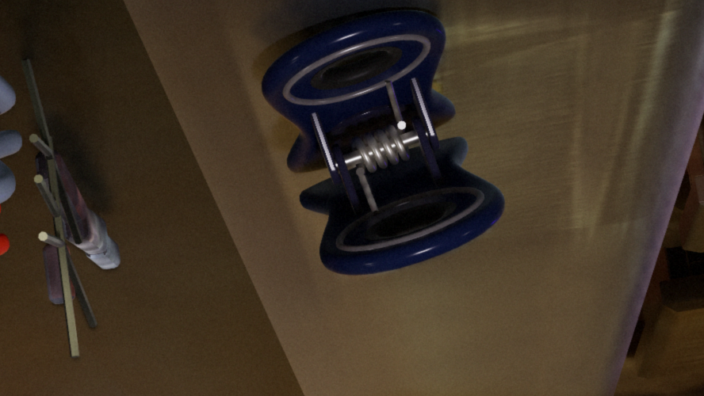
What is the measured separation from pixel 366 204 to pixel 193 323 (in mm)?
242

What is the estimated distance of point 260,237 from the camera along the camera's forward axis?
25.51 inches

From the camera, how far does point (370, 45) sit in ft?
1.580

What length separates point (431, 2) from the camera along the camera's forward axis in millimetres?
486

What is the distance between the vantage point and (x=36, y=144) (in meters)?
0.471

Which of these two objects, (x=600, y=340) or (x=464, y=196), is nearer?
(x=464, y=196)

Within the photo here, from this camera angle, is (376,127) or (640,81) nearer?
(376,127)

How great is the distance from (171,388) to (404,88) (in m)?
0.352

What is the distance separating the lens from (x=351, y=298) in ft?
2.445

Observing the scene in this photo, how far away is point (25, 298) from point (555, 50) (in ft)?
0.639

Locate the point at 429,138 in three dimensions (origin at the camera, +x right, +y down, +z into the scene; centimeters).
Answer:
(1.4, -1.1, 50.7)

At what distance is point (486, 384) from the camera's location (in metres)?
0.953

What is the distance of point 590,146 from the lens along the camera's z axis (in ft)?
2.033

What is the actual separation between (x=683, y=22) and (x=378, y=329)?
0.286 m

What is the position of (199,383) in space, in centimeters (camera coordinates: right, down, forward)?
(-4.6, 5.6, 84.1)

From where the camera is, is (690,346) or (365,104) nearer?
(365,104)

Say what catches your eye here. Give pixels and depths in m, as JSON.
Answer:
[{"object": "clamp", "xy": [441, 198], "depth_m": 0.498}]

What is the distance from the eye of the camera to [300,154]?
1.715 feet
